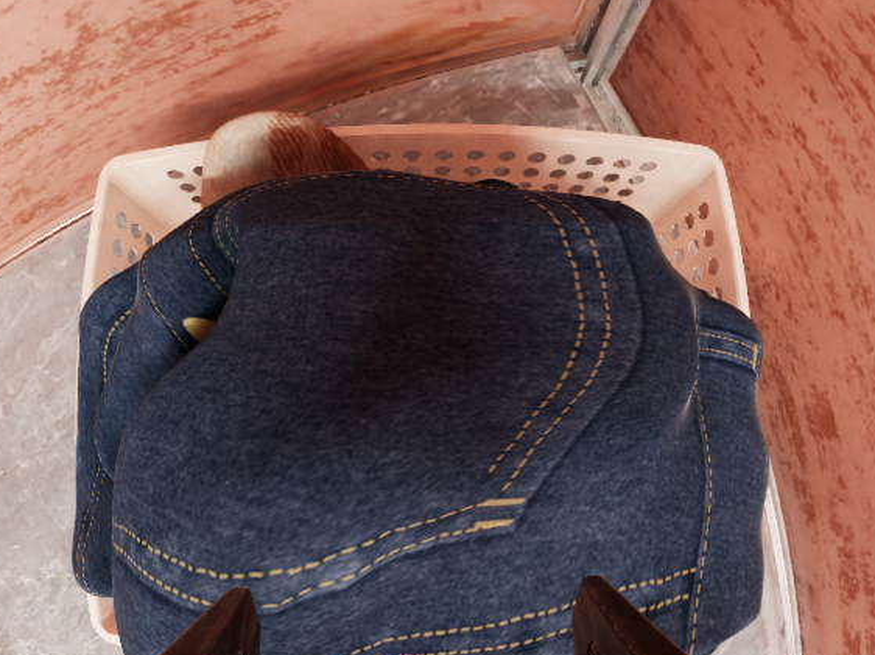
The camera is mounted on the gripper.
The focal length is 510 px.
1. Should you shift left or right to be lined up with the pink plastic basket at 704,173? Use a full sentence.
Horizontally, the pink plastic basket at 704,173 is offset from the gripper to the right.
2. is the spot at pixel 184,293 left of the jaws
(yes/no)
Yes.
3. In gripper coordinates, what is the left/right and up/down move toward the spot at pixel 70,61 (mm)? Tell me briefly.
Move the gripper 186 mm left and 156 mm up.
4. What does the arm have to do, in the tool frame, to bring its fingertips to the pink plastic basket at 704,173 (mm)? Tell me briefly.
You'd move 164 mm right, 88 mm up and 191 mm forward.
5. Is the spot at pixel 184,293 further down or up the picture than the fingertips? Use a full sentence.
In the picture, the spot at pixel 184,293 appears further up.
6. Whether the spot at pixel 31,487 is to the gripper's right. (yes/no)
No.
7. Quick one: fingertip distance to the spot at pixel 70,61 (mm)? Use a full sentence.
The gap between the jaw tips and the spot at pixel 70,61 is about 306 mm.
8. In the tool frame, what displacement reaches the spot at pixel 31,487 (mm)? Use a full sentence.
It's 278 mm left, 119 mm down and 163 mm forward in the gripper's frame.
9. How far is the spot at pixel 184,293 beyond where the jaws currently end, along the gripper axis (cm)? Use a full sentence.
Looking down the gripper's axis, the fingertips are behind the spot at pixel 184,293 by 7.7 cm.
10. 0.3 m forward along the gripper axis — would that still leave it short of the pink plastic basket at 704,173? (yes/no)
No.
